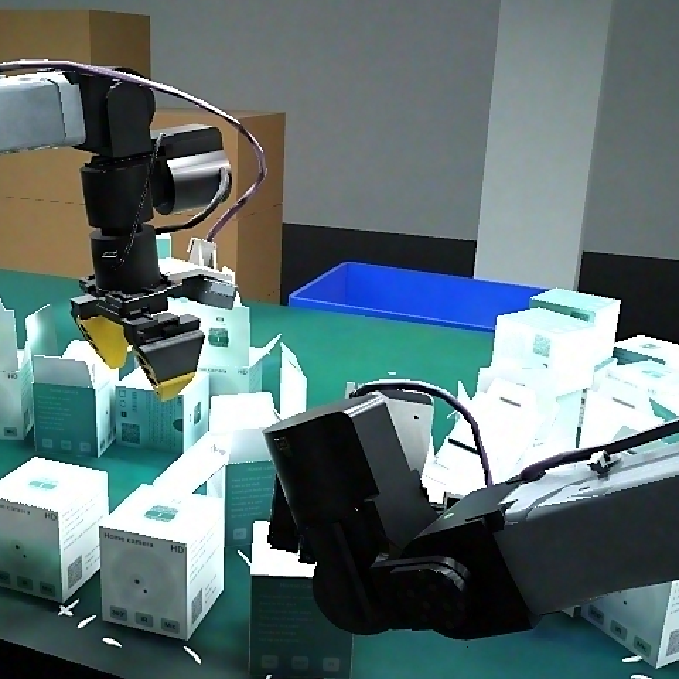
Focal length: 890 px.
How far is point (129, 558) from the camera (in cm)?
79.7
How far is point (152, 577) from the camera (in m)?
0.79
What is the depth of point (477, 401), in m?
0.96
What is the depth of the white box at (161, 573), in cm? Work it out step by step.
Actual size: about 13.4 cm
Opposite edges: (161, 488), (161, 633)
Apparent size = 633 - 488 = 145 px
Depth = focal length * actual size / apparent size = 890 * 13.4 / 145 = 82.2 cm
